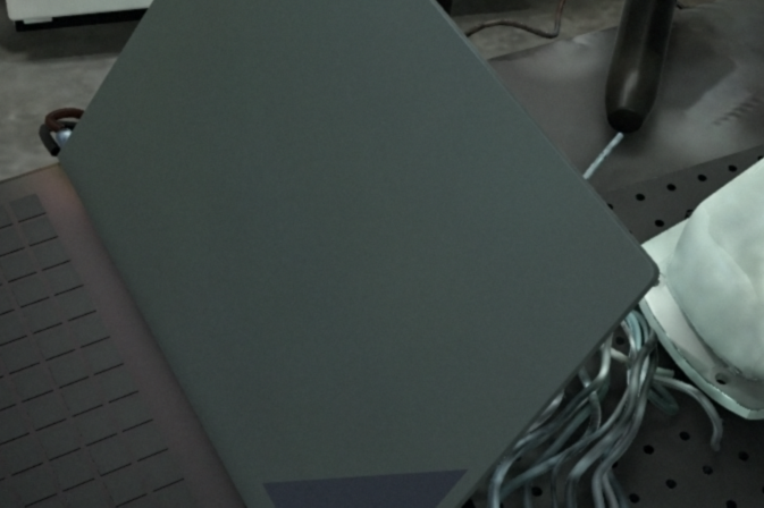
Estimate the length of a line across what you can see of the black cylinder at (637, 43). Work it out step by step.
Actual size ≈ 3.8 cm
Opposite edges: (615, 39), (666, 49)
Size in the image = √((666 - 615)² + (49 - 39)²) = 52 px
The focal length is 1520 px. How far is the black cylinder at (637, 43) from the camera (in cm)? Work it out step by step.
Distance from the camera = focal length × actual size / size in the image = 1520 × 3.8 / 52 = 111.1 cm
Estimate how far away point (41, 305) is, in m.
0.80
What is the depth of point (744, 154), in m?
1.08
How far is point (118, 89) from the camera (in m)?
0.84
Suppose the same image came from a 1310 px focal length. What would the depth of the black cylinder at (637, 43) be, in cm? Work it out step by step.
Distance from the camera = focal length × actual size / size in the image = 1310 × 3.8 / 52 = 95.7 cm
